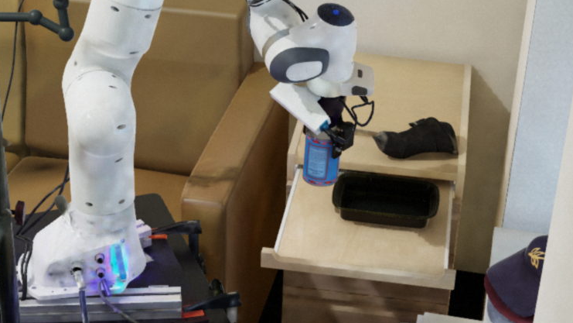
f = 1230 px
Along the camera's viewing axis, the black tray at [416, 212] is 2.59 m out.
In camera coordinates, the point at [15, 80] has a depth of 3.22 m.
Depth comparison of the point at [556, 56] and the point at [435, 129]: the farther is the point at [435, 129].
A straight line from the black sock at [414, 139] to the black tray at [416, 212] would be 0.19 m long.
Along the camera's viewing axis, the black sock at [414, 139] is 2.70 m out.
The estimated depth of the point at [359, 205] from the camera is 2.61 m.
A straight line from the point at [359, 205] to the point at [487, 54] would be 0.70 m long.
